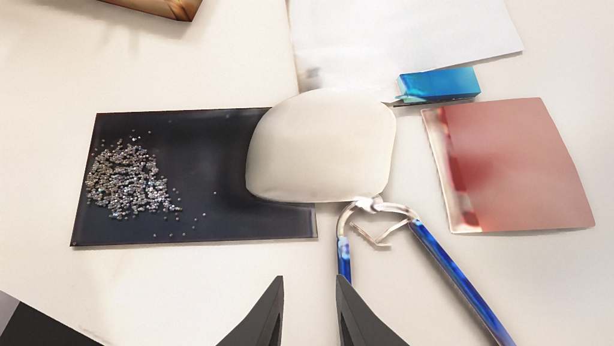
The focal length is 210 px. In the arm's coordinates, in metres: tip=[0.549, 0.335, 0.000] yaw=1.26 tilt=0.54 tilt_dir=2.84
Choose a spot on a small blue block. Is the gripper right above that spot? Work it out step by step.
Small blue block: pixel (421, 84)
Going straight down, the gripper lands at: (309, 267)
Gap right in the picture ~ 0.094 m
Gap up in the picture ~ 0.139 m
Picture right, in the arm's axes = (cos(yaw), sin(yaw)) = (cos(1.26), sin(1.26)) = (0.306, 0.952)
Picture up, in the arm's axes = (-sin(yaw), cos(yaw)) = (-0.952, 0.306)
Move = gap right * picture right + gap up * picture up = 0.094 * (0.306, 0.952) + 0.139 * (-0.952, 0.306) = (-0.104, 0.132) m
New position = tip + move = (0.549, 0.335) + (-0.104, 0.132) = (0.445, 0.467) m
Distance to move = sqrt((-0.104)**2 + 0.132**2) = 0.168 m
Lined up (within 0.02 m)? 0.168 >= 0.02, so no
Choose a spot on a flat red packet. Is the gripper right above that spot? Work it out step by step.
Flat red packet: pixel (495, 181)
Going straight down, the gripper lands at: (309, 267)
Gap right in the picture ~ 0.137 m
Gap up in the picture ~ 0.058 m
Picture right, in the arm's axes = (cos(yaw), sin(yaw)) = (cos(1.26), sin(1.26)) = (0.306, 0.952)
Picture up, in the arm's axes = (-sin(yaw), cos(yaw)) = (-0.952, 0.306)
Move = gap right * picture right + gap up * picture up = 0.137 * (0.306, 0.952) + 0.058 * (-0.952, 0.306) = (-0.013, 0.148) m
New position = tip + move = (0.549, 0.335) + (-0.013, 0.148) = (0.536, 0.483) m
Distance to move = sqrt((-0.013)**2 + 0.148**2) = 0.149 m
Lined up (within 0.02 m)? 0.149 >= 0.02, so no
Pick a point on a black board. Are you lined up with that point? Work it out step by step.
Black board: pixel (187, 149)
Going straight down, the gripper lands at: (309, 267)
Gap right in the picture ~ -0.097 m
Gap up in the picture ~ 0.089 m
Picture right, in the arm's axes = (cos(yaw), sin(yaw)) = (cos(1.26), sin(1.26)) = (0.306, 0.952)
Picture up, in the arm's axes = (-sin(yaw), cos(yaw)) = (-0.952, 0.306)
Move = gap right * picture right + gap up * picture up = -0.097 * (0.306, 0.952) + 0.089 * (-0.952, 0.306) = (-0.114, -0.065) m
New position = tip + move = (0.549, 0.335) + (-0.114, -0.065) = (0.435, 0.270) m
Distance to move = sqrt((-0.114)**2 + (-0.065)**2) = 0.131 m
Lined up (within 0.02 m)? 0.131 >= 0.02, so no
